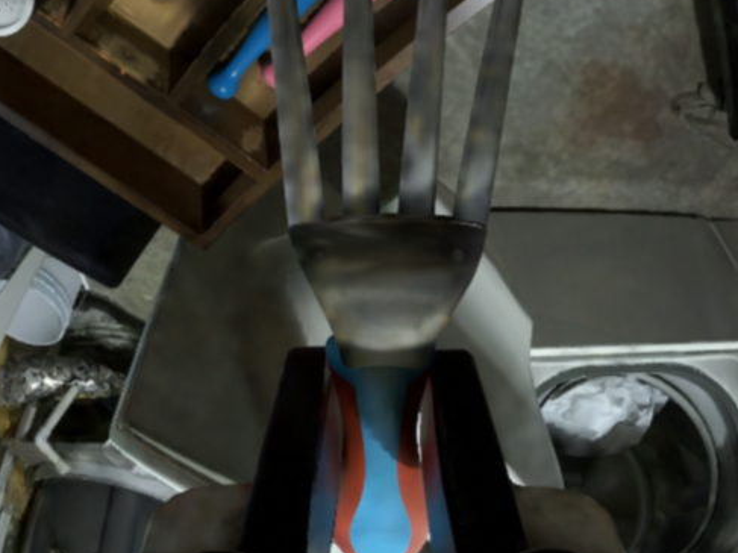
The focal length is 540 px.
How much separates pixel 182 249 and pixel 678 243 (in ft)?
3.508

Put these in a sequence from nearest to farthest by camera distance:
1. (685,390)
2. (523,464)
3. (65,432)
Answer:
(523,464)
(685,390)
(65,432)

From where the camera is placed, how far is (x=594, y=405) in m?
0.950

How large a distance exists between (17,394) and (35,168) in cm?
122.2

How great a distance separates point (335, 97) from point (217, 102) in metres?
0.069

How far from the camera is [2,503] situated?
3.996ft

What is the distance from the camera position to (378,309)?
0.207 feet

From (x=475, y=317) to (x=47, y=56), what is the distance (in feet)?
1.509

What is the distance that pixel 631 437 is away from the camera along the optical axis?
1043 mm

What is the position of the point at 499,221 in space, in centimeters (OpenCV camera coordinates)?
(27.9, -12.0, 114.1)

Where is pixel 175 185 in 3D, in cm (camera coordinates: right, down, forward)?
(-12.4, -6.0, 33.0)

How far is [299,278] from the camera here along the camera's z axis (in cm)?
40.4

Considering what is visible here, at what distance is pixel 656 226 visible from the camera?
3.654 ft

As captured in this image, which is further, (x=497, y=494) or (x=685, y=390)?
(x=685, y=390)

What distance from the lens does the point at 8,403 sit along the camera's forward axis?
122.8 centimetres

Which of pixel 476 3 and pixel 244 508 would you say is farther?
pixel 476 3

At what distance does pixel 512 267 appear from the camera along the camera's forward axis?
1039mm

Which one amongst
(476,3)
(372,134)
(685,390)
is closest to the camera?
(372,134)

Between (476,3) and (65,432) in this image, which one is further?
(65,432)

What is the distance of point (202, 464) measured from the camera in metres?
0.323

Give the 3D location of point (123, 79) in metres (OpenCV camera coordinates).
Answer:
(-0.125, -0.104, 0.248)

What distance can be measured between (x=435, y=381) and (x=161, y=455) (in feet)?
0.741

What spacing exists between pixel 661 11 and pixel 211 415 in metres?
1.012
